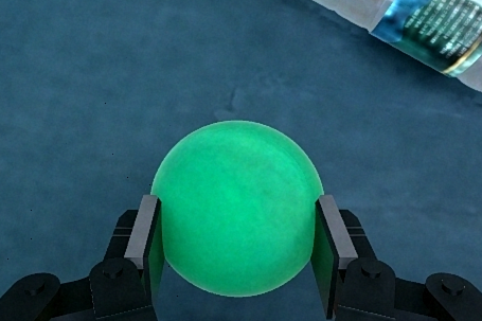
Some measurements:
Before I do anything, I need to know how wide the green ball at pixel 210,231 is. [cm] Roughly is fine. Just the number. 5
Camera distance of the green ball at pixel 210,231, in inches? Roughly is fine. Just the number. 6
